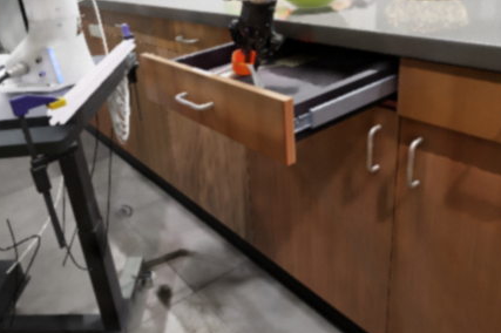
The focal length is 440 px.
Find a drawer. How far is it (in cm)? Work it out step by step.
Pixel: (469, 110)
Opposite edges: (481, 137), (492, 70)
Apparent size = √((492 − 481)² + (137 − 70)²) = 68 px
True size ≈ 11.7 cm
Distance from the camera = focal length × true size ÷ apparent size = 440 × 11.7 ÷ 68 = 75.7 cm
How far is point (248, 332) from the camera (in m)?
1.336
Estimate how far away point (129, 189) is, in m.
2.201
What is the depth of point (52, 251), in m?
1.815
